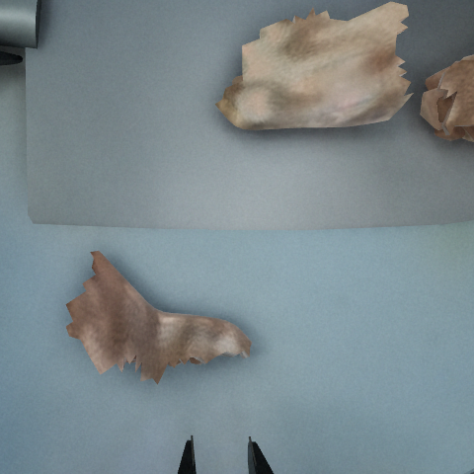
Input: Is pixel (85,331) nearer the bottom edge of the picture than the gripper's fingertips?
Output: No.
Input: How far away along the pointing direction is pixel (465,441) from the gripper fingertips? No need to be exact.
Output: The remaining forward travel before the fingers are even with pixel (465,441) is 4cm.
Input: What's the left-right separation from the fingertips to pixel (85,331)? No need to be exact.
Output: Lining my fingers up with pixel (85,331) takes a sideways move of 4cm left.
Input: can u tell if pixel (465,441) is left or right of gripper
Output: Relative to the gripper, pixel (465,441) is on the right.
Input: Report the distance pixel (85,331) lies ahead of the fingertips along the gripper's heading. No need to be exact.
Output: Looking down the gripper's axis, the fingertips are behind pixel (85,331) by 4cm.
